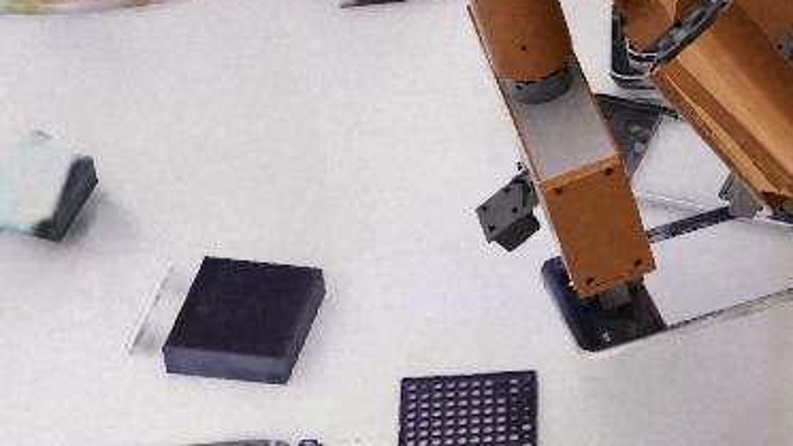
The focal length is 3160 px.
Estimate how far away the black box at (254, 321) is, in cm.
183.9
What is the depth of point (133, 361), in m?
1.85
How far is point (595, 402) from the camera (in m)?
1.81
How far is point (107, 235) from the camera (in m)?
1.94
